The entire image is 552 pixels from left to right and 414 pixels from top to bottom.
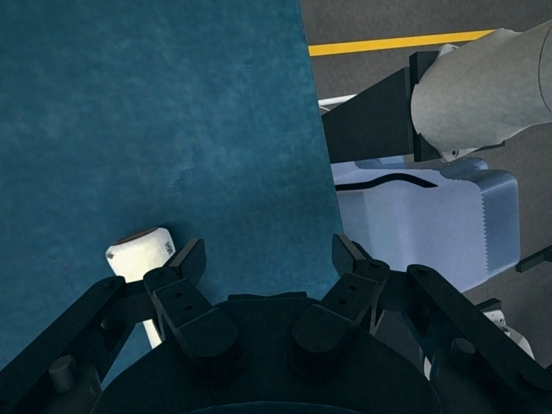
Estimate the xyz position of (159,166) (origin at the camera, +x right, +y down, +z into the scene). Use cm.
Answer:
(-14.7, -5.1, 27.6)

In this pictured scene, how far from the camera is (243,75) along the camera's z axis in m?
0.289

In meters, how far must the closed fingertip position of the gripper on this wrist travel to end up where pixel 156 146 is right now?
0.212

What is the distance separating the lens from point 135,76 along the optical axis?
0.257 m

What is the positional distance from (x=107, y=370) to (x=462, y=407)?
0.111 meters

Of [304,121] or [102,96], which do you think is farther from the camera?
[304,121]

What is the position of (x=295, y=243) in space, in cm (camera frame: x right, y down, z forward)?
(3.1, 5.7, 34.0)

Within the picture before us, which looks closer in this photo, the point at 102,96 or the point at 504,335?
the point at 504,335

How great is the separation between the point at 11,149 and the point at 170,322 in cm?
31.8

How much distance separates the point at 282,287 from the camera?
1.127ft

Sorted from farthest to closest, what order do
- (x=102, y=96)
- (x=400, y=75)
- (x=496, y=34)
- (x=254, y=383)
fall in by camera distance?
(x=400, y=75) > (x=496, y=34) > (x=102, y=96) > (x=254, y=383)

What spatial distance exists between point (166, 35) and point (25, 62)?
0.479ft

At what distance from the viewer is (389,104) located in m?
0.397

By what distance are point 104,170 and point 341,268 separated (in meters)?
0.287

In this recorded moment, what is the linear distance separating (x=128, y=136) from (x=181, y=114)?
0.223 ft

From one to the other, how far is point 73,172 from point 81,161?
0.050ft

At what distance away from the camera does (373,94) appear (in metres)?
0.429

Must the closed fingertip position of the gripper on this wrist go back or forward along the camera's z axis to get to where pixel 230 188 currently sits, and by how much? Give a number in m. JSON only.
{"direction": "forward", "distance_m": 0.150}

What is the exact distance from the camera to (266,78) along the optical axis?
29.7 centimetres

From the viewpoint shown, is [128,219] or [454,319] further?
[128,219]

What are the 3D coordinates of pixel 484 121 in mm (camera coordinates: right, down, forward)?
(278, -115, 292)

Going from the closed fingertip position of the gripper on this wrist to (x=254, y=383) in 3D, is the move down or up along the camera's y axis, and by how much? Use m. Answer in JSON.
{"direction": "down", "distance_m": 0.016}

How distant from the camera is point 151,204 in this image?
27.9cm

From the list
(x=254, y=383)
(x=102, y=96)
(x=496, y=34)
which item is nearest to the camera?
(x=254, y=383)

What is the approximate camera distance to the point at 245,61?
28.8 cm

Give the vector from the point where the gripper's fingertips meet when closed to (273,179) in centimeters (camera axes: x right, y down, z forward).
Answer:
(0.1, -6.7, 16.4)

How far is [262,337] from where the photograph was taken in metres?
0.066
